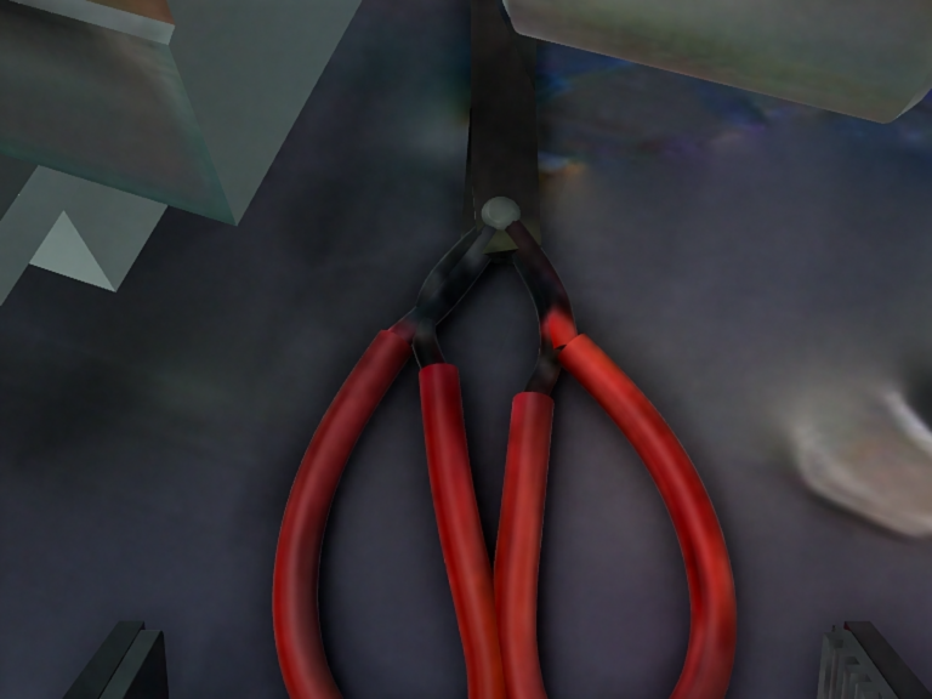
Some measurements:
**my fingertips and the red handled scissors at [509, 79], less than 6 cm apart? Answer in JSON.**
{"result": false}

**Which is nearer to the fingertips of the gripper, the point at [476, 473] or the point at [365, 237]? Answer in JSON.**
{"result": "point at [476, 473]"}

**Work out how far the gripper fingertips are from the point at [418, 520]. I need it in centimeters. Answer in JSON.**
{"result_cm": 3.8}

